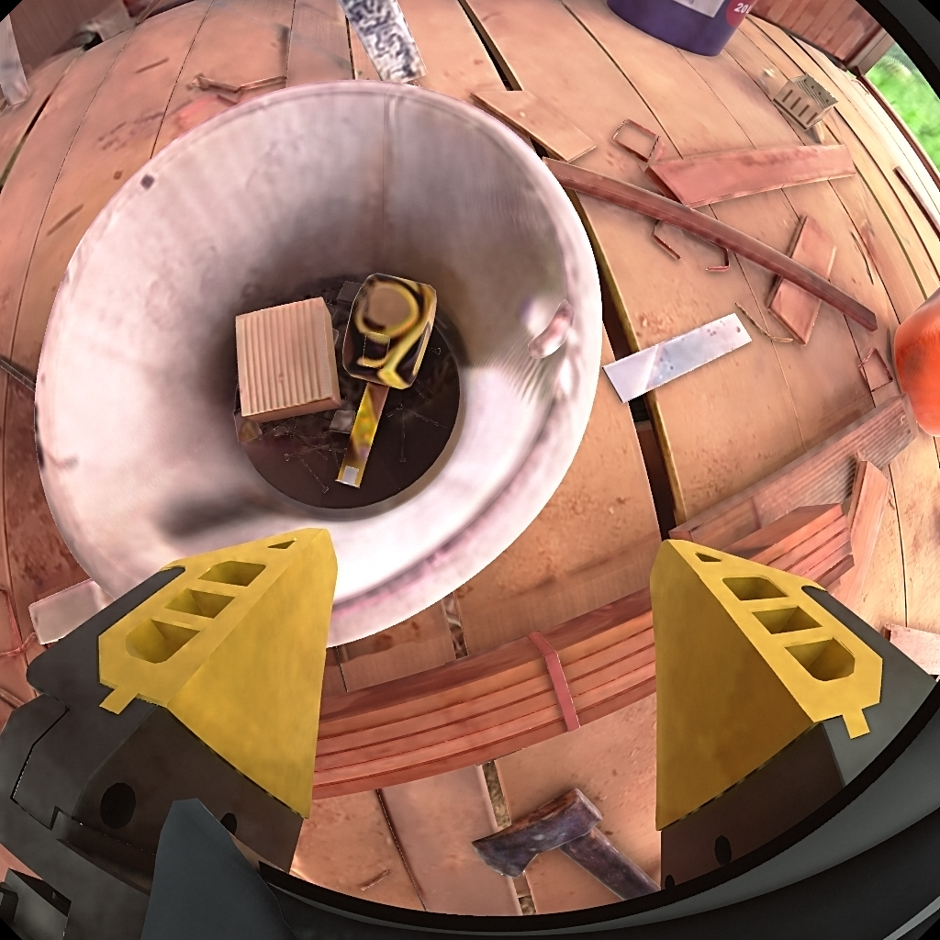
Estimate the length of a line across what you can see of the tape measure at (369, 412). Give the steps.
Physical size: about 15.2 cm
Opposite edges: (352, 485), (401, 278)
Apparent size = sqrt((401 - 352)^2 + (485 - 278)^2) = 213 px
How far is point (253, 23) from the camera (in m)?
0.440
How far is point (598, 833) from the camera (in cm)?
30.9
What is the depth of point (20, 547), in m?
0.303
